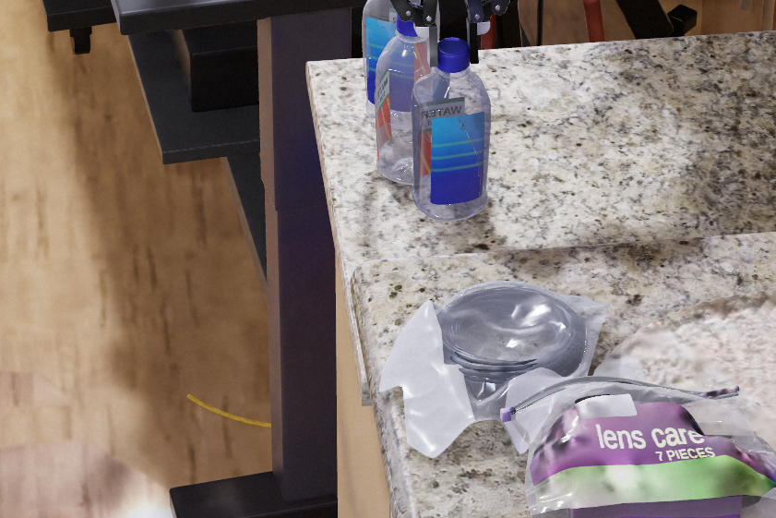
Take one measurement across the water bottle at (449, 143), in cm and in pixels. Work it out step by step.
Physical size ≈ 7.2 cm
Opposite edges: (412, 143), (489, 143)
Size in pixels = 489 - 412 = 77 px
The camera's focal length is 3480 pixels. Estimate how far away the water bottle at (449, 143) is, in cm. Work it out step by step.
Depth = focal length × physical size / size in pixels = 3480 × 7.2 / 77 = 325.4 cm
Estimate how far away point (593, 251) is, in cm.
297.1
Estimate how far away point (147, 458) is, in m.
4.236
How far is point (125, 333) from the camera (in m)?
4.426
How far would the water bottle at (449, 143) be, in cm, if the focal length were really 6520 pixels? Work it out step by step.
Depth = focal length × physical size / size in pixels = 6520 × 7.2 / 77 = 609.7 cm
